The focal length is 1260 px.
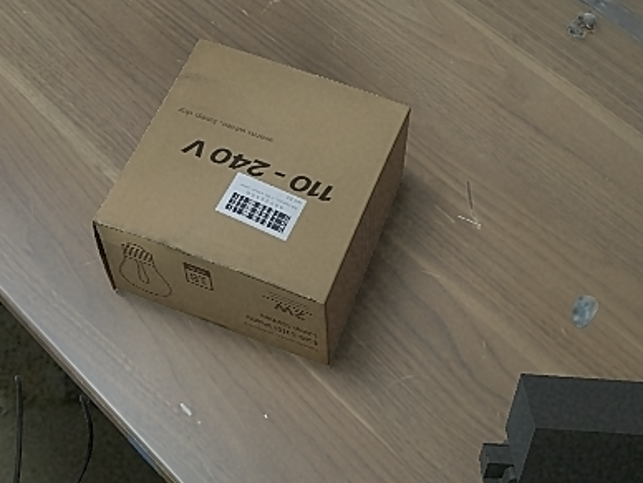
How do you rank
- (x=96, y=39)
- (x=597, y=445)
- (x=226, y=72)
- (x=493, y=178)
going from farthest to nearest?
(x=96, y=39)
(x=493, y=178)
(x=226, y=72)
(x=597, y=445)

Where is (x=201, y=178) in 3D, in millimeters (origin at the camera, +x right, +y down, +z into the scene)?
(-74, -39, 777)

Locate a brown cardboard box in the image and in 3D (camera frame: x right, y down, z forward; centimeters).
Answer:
(264,145), at (-3.6, -6.0, 78.9)

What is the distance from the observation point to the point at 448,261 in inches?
33.42

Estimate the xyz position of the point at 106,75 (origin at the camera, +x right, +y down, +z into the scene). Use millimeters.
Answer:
(-158, -122, 921)

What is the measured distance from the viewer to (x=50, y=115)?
904mm

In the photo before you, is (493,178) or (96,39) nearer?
(493,178)

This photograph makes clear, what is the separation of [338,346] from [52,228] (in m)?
0.214

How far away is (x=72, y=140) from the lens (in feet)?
2.932

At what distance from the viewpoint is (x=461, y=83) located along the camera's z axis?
3.012 ft

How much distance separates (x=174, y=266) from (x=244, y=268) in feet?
0.173

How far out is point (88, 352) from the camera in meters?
0.816

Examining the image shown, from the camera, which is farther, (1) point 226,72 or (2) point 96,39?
(2) point 96,39

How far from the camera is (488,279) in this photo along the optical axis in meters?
0.843

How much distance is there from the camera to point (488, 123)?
902 millimetres

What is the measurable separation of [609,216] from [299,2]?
0.925 ft

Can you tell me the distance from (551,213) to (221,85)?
242 millimetres

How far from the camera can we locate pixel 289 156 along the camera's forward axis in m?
0.785
